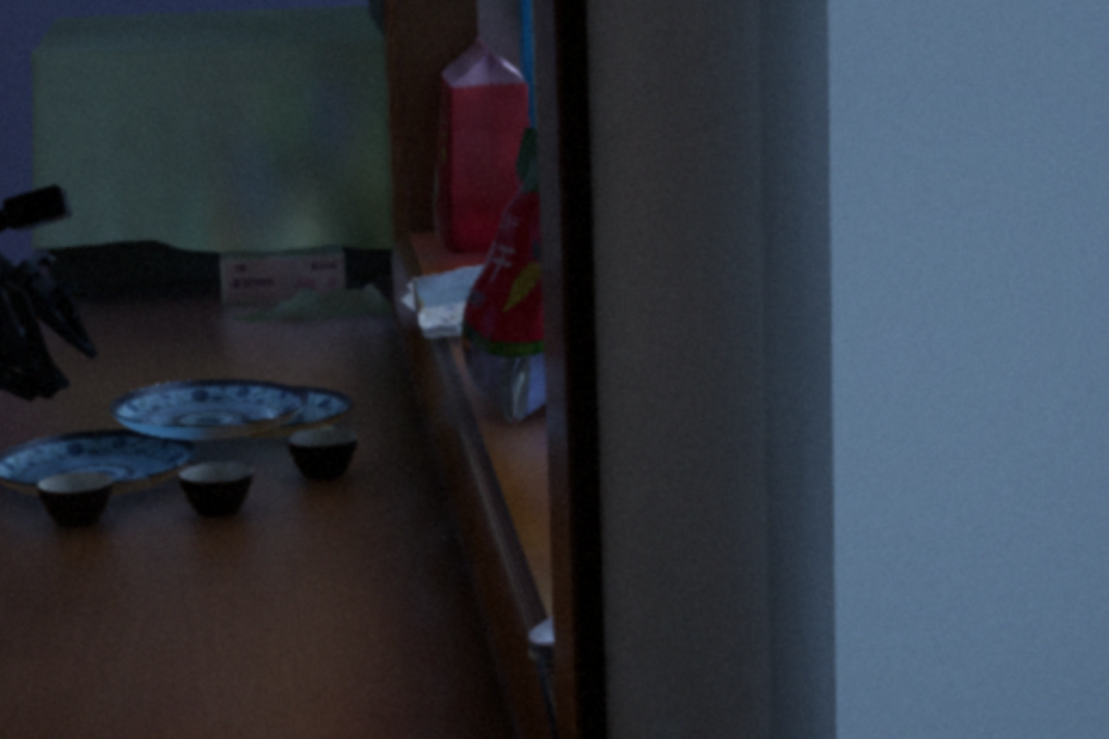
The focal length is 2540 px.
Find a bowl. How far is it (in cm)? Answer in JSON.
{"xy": [87, 495], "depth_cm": 205.1}
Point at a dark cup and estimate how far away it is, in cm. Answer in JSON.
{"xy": [330, 449], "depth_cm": 216.7}
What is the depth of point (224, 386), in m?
2.379
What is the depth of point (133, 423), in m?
2.232
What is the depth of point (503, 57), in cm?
276.5
